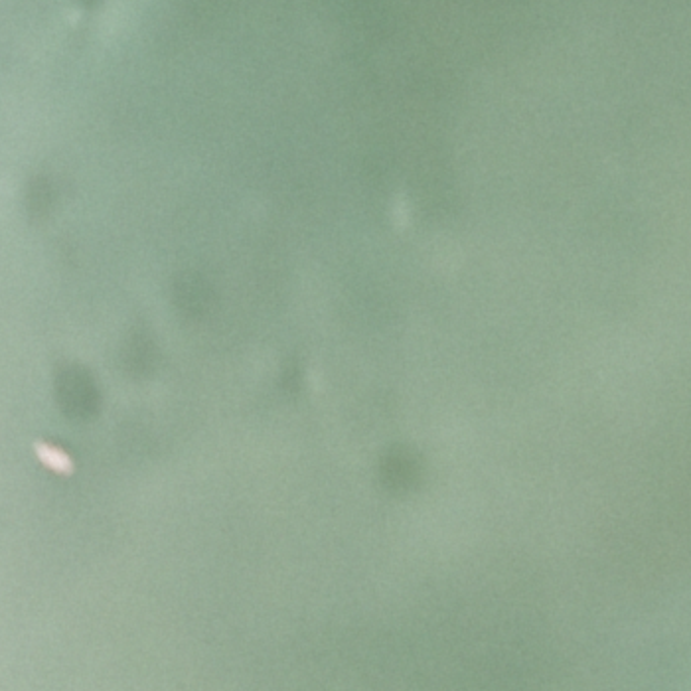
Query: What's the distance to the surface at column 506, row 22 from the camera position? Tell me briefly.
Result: From the lens, the surface at column 506, row 22 is about 0.133 m away.
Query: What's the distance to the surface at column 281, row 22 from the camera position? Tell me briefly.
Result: From the lens, the surface at column 281, row 22 is about 0.151 m away.
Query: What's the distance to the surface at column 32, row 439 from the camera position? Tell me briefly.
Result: From the lens, the surface at column 32, row 439 is about 0.196 m away.
